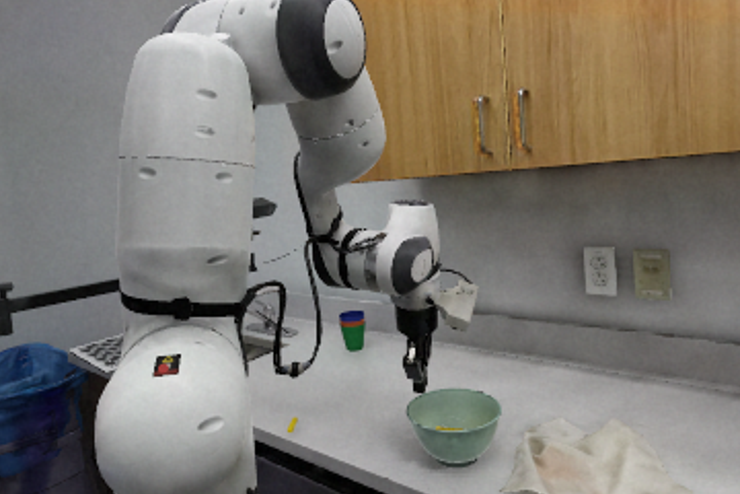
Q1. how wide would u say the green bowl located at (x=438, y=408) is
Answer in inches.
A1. Approx. 5.6 inches.

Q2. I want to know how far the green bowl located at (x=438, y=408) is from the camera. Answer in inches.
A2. Approx. 38.4 inches.

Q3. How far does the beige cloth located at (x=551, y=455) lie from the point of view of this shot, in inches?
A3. Approx. 33.1 inches.

